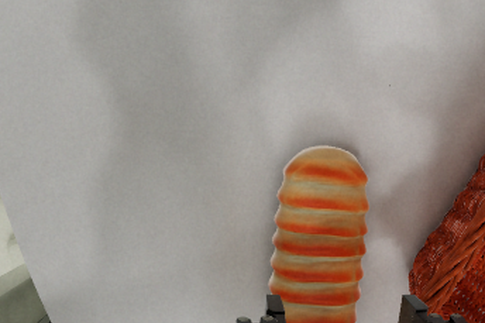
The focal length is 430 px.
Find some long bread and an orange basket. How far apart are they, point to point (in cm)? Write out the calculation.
Long bread: at (329, 222), depth ≈ 26.1 cm
Orange basket: at (465, 223), depth ≈ 24.8 cm
Gap across the image ≈ 8.9 cm
Depth gap = 26.1 - 24.8 = 1.3 cm
Distance = √(gap across the image² + depth gap²) = √(8.9² + 1.3²) = 9.0 cm
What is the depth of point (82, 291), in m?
0.299
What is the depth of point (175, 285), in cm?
30.2
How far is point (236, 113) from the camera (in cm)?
30.3
